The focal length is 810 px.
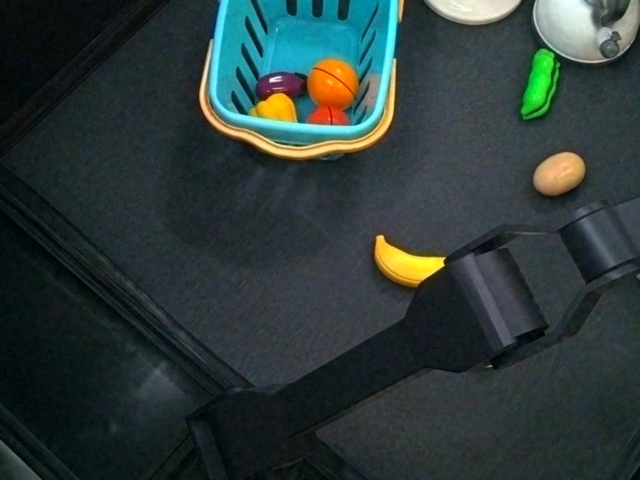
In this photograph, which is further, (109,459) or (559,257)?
(559,257)

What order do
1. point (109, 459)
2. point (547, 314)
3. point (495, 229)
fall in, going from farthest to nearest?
point (547, 314)
point (109, 459)
point (495, 229)

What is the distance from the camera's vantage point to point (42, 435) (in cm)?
81.5

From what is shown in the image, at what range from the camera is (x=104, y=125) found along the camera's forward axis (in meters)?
0.929

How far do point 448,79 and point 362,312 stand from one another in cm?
30.1

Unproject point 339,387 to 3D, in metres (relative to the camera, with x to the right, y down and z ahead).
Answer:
(0.015, 0.113, 0.621)

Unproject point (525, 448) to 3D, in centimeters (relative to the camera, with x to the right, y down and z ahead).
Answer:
(20.6, 20.9, 81.3)

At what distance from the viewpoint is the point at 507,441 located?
2.674 feet

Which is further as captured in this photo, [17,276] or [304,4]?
[304,4]

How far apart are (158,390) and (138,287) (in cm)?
11.3

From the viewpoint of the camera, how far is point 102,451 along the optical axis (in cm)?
81.0

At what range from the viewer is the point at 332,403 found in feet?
2.050

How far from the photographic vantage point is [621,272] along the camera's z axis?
493mm

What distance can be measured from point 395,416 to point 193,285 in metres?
0.252

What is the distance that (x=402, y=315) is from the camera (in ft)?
2.814

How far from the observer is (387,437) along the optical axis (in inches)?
32.10

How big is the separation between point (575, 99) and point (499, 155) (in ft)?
0.390

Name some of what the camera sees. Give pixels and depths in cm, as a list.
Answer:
- oval toy food [564,174]: 87.0 cm
- orange fruit [323,83]: 88.5 cm
- green toy vegetable [545,74]: 91.9 cm
